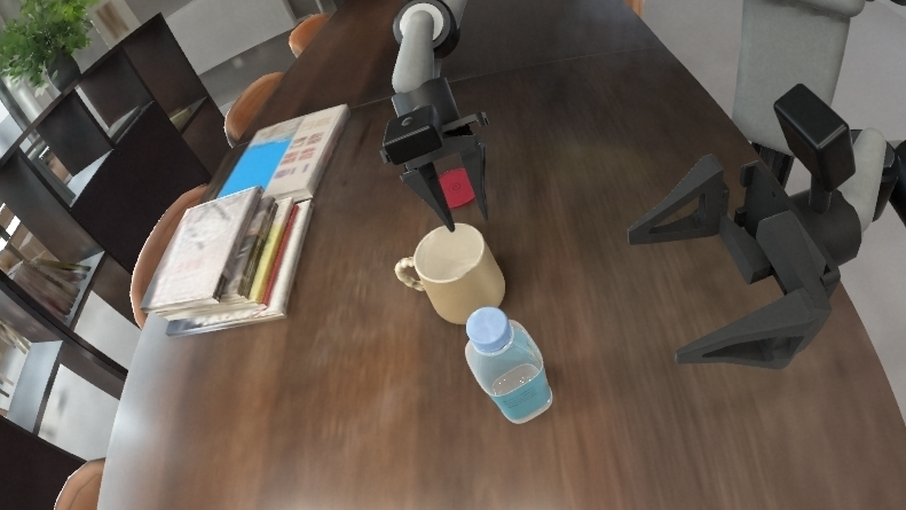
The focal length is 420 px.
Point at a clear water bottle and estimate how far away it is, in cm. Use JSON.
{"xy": [509, 386], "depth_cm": 31.3}
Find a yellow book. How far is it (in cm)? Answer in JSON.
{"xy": [264, 269], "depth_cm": 59.3}
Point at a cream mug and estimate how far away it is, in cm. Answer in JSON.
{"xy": [465, 264], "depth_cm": 54.3}
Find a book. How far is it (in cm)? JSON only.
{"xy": [203, 244], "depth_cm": 61.5}
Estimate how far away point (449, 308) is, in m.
0.47
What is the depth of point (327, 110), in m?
0.91
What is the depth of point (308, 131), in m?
0.87
